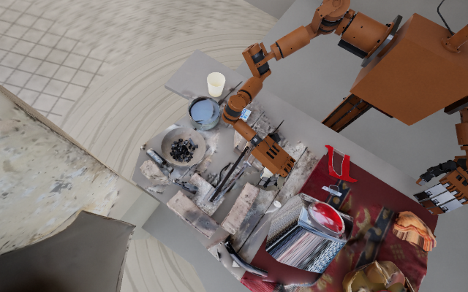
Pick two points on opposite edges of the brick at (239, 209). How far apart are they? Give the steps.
Real span ~ 21.7 cm
Opposite edges: (226, 231), (254, 186)
Span in pixels = sqrt((254 - 226)**2 + (231 - 186)**2) = 53 px
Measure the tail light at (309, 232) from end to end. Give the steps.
Real span ~ 29.4 cm
Opposite edges: (294, 267), (323, 202)
Span in pixels = sqrt((323 - 294)**2 + (267 - 202)**2) = 71 px
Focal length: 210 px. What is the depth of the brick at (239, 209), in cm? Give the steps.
Depth = focal length * real span / span in pixels = 210 * 21.7 / 53 = 86.0 cm
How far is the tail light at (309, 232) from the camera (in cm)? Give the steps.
Depth = focal length * real span / span in pixels = 210 * 29.4 / 71 = 87.0 cm
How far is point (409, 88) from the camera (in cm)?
82.0
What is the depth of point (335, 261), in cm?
95.9
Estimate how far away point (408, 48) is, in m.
0.723
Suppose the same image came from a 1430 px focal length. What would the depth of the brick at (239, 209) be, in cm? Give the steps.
Depth = focal length * real span / span in pixels = 1430 * 21.7 / 53 = 585.5 cm
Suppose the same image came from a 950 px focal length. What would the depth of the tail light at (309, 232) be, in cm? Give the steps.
Depth = focal length * real span / span in pixels = 950 * 29.4 / 71 = 393.4 cm
